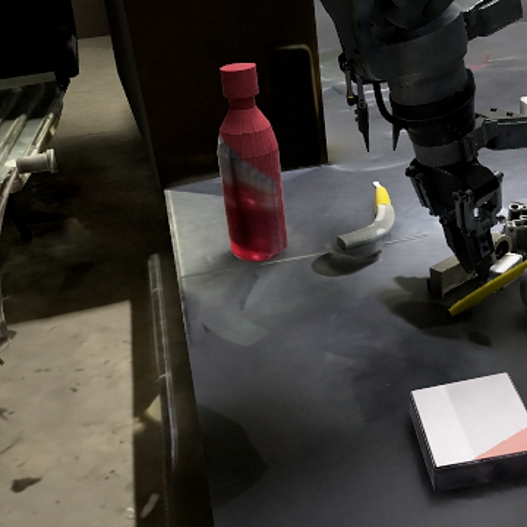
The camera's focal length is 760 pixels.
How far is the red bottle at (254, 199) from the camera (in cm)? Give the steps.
Real span ≈ 18.3 cm
Edge pixels: (240, 98), (263, 260)
Span in the image = √((263 - 240)² + (260 - 98)²) = 164 px
Distance from the camera = focal length · real span / span in the image = 760 · 18.3 / 164 = 84.8 cm
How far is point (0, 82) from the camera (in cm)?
132.8
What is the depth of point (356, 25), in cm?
54.7
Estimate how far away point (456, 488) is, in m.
0.519
